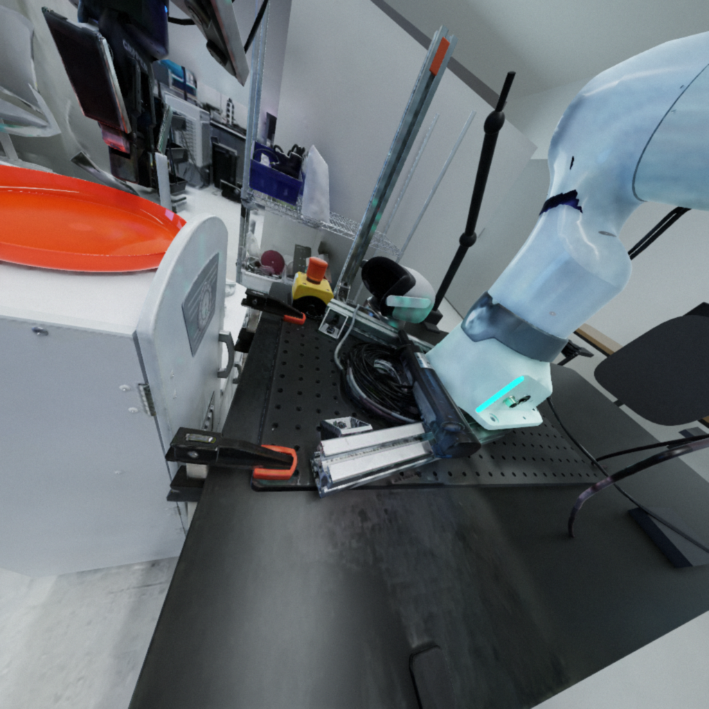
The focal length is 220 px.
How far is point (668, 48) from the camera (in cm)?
18.8
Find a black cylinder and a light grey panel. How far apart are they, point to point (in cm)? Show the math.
Black cylinder: at (442, 416), depth: about 26.7 cm
Light grey panel: at (178, 391), depth: about 24.1 cm
Offset in the image plane: about 29.6 cm
Depth offset = 26.7 - 24.1 = 2.6 cm
Distance = sqrt(offset in the image plane^2 + depth offset^2) = sqrt(29.6^2 + 2.6^2) = 29.7 cm
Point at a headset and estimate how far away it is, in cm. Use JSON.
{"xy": [410, 298], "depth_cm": 42.8}
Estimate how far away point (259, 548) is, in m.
0.185
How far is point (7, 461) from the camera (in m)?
0.222
